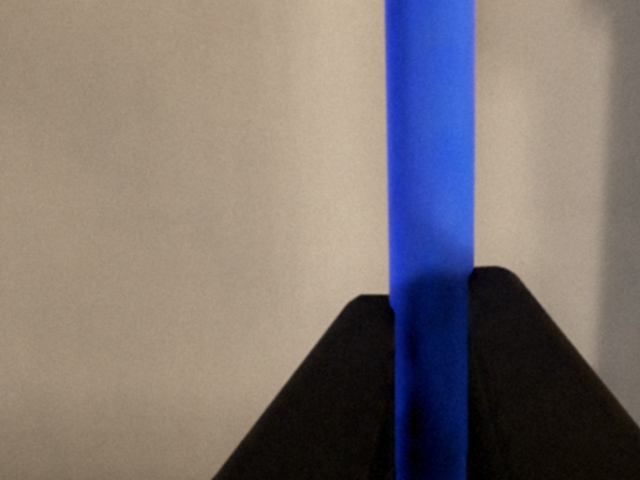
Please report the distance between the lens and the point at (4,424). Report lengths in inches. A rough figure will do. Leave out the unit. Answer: 6
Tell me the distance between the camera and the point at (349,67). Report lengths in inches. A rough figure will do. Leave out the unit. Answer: 6
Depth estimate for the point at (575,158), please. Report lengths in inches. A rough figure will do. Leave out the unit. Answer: 6
